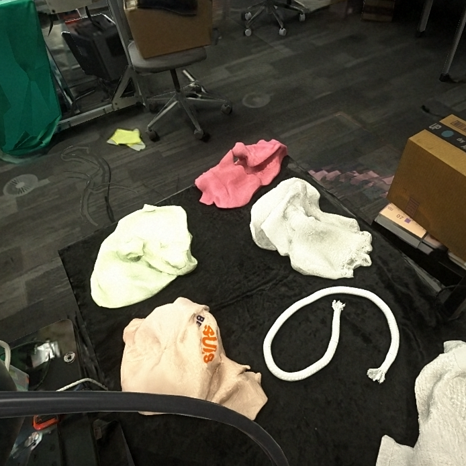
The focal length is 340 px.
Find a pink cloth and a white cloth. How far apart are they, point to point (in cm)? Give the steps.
Pink cloth: at (235, 191), depth ≈ 82.1 cm
White cloth: at (295, 213), depth ≈ 66.4 cm
Gap across the image ≈ 14.1 cm
Depth gap = 82.1 - 66.4 = 15.7 cm
Distance = sqrt(gap across the image^2 + depth gap^2) = sqrt(14.1^2 + 15.7^2) = 21.1 cm
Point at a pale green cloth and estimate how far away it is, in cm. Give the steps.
Pixel: (150, 254)
Edge pixels: (91, 287), (187, 225)
Size in pixels = sqrt((187 - 91)^2 + (287 - 225)^2) = 114 px
Real size ≈ 22.9 cm
Distance from the camera = focal length * real size / size in pixels = 340 * 22.9 / 114 = 68.3 cm
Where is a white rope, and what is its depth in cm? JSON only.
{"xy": [267, 351], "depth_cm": 58.9}
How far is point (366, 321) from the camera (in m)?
0.622
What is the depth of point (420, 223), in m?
1.146
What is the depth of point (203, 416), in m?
0.122
